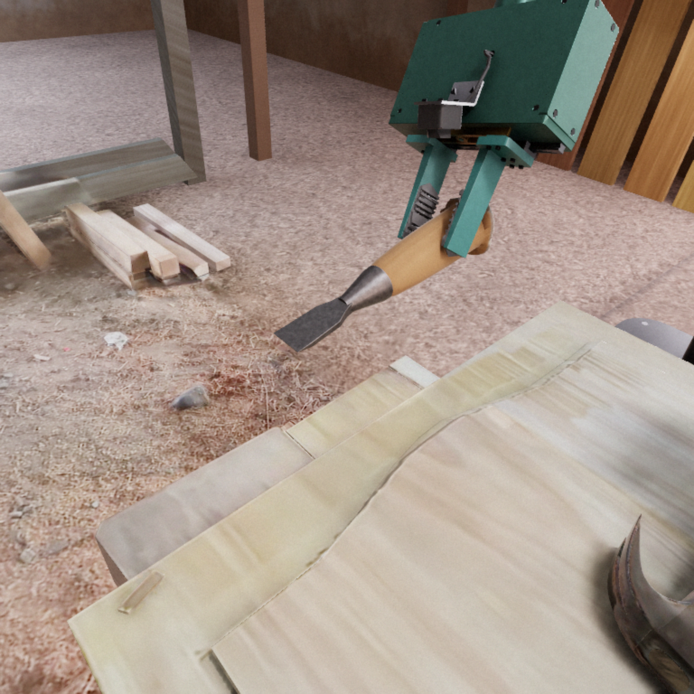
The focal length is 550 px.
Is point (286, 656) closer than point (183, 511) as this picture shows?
Yes

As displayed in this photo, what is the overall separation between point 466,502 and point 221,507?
0.522ft

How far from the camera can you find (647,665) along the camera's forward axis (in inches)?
10.68

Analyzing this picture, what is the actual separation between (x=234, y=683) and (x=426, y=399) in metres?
0.240

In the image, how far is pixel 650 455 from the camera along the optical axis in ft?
1.272

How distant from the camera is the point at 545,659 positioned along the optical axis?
10.97 inches

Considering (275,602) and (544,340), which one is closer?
(275,602)

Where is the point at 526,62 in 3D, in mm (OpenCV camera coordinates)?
(122, -193, 377)

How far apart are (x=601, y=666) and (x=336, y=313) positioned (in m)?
0.251

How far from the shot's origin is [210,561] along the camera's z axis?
0.324 meters

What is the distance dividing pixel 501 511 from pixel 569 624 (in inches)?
2.87

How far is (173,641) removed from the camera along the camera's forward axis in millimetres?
288

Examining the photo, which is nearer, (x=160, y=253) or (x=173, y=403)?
(x=173, y=403)

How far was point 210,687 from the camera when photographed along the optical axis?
271 millimetres

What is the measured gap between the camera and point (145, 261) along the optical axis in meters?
1.951

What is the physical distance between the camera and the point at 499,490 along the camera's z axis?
0.360 m

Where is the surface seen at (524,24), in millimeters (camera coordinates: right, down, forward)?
(123, -223, 384)

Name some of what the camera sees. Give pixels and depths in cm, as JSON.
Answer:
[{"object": "small beige wood chip", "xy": [157, 579], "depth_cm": 31.0}, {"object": "grey stone", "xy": [198, 393], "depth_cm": 149.4}, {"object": "timber beam", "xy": [123, 276], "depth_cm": 194.5}, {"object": "wooden handled chisel", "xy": [406, 254], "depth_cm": 40.5}]
